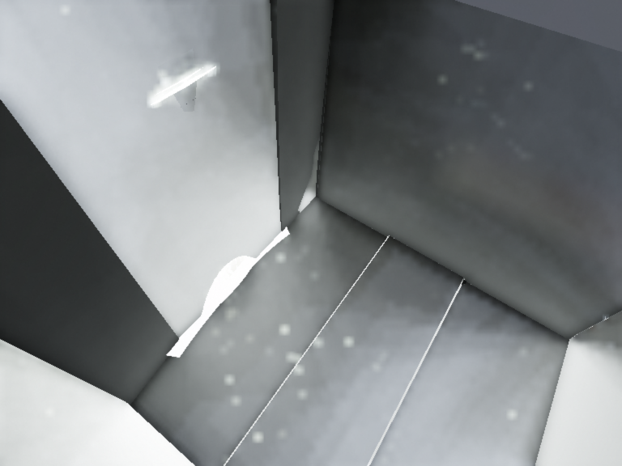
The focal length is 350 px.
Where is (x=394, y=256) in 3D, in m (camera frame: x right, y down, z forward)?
(0.087, 0.024, 0.365)

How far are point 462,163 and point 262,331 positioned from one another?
0.220 m

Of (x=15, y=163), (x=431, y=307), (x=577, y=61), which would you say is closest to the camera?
(x=15, y=163)

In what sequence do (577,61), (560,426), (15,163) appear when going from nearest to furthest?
1. (15,163)
2. (577,61)
3. (560,426)

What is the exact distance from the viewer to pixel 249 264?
34.5 centimetres

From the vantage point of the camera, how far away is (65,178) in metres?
0.149

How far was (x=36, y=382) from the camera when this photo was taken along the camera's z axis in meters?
0.141

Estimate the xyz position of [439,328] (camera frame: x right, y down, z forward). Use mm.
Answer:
(120, 89, 327)

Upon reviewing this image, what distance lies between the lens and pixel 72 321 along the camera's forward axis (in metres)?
0.184

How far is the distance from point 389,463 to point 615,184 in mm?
247

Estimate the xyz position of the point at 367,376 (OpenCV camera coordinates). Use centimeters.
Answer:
(4.8, 12.2, 29.6)

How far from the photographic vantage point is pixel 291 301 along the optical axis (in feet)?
1.095

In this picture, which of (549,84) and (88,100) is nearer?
(88,100)

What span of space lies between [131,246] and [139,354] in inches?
3.98

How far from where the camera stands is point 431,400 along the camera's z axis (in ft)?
0.957

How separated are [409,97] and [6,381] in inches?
10.62

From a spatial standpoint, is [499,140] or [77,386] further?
[499,140]

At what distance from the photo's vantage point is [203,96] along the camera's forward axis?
0.625 feet

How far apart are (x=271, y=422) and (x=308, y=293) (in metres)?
0.115

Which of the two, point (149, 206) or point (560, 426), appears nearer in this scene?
point (149, 206)

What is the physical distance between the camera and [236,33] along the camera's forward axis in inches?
7.36

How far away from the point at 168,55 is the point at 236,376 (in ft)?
0.793

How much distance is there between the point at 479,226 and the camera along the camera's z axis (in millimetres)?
300
